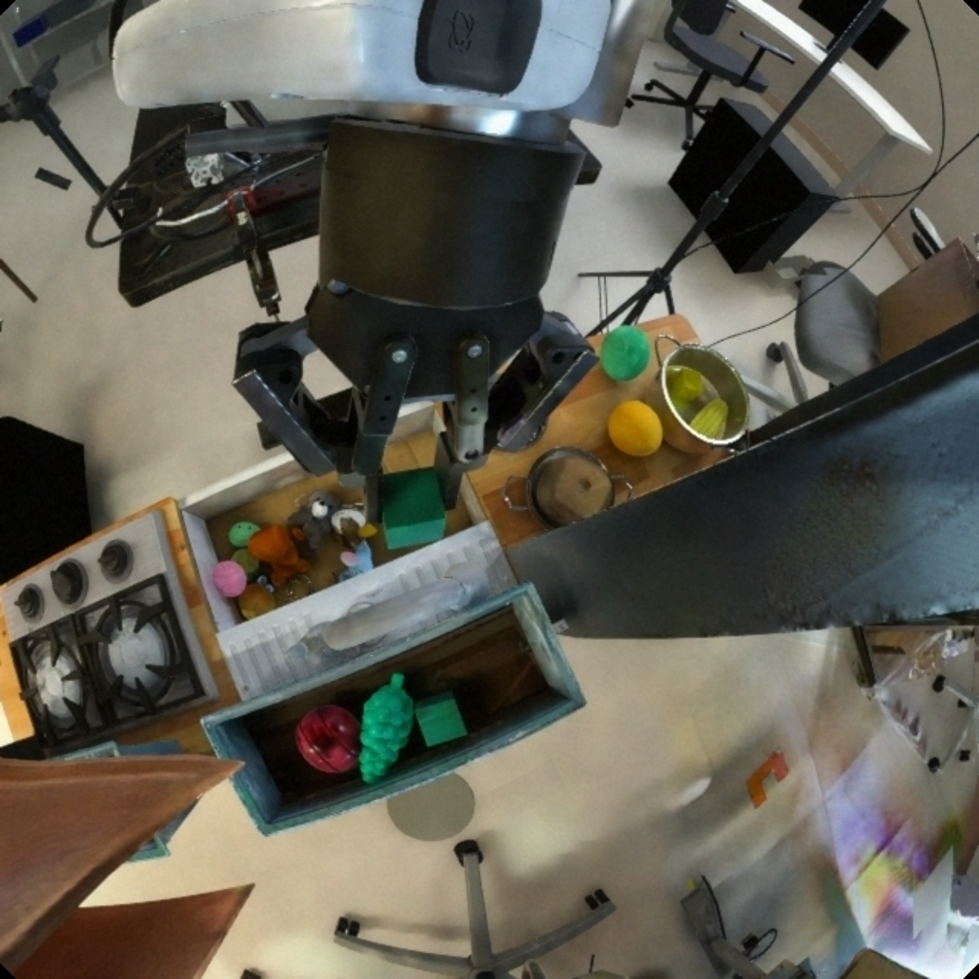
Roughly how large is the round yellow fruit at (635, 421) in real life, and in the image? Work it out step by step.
Real span ≈ 6.2 cm
Edge pixels: (635, 400), (635, 455)
Span in the image = 455 − 400 = 55 px
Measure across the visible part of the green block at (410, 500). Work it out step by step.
Real span ≈ 3.9 cm
Edge pixels: (405, 471), (419, 544)
Span in the image = √((419 − 405)² + (544 − 471)²) = 74 px
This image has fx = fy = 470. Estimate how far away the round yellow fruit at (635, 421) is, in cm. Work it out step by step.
Distance = focal length × real span / span in the image = 470 × 6.2 / 55 = 53.0 cm
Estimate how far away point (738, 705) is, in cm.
107.6
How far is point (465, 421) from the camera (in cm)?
17.9
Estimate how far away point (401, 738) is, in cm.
30.0
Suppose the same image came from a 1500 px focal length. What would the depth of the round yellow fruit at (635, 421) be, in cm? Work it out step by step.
Distance = focal length × real span / span in the image = 1500 × 6.2 / 55 = 169.1 cm
